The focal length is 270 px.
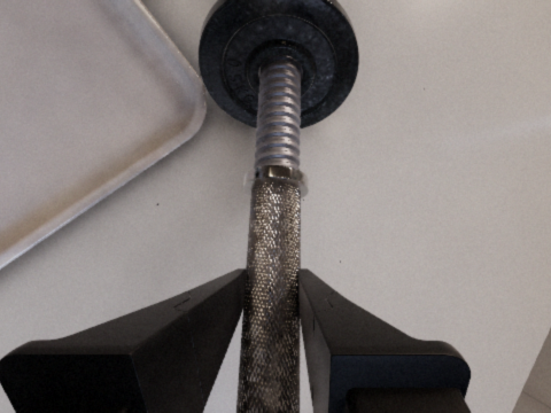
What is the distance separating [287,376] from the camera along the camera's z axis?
0.344ft

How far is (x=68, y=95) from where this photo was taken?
181 mm

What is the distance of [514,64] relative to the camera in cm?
26.7

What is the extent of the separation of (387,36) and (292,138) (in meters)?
0.172

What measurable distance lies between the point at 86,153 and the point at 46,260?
0.232 ft

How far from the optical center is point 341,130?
0.225 metres

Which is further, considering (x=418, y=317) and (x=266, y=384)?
(x=418, y=317)

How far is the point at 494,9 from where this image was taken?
0.259 m

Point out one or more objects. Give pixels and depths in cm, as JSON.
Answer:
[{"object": "silver dumbbell bar", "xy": [277, 280], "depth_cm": 11.5}]

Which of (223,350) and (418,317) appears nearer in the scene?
(223,350)

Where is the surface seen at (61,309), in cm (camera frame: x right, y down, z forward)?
(-13.2, 6.4, 18.7)

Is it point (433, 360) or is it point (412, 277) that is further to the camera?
point (412, 277)

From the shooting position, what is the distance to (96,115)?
0.606 feet

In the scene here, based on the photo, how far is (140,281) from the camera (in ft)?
0.643

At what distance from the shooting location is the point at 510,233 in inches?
10.63

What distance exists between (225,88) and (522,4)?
34.5cm

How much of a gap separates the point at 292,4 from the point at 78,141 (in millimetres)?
150

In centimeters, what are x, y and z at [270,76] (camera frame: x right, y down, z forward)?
(-0.2, -7.2, 15.3)
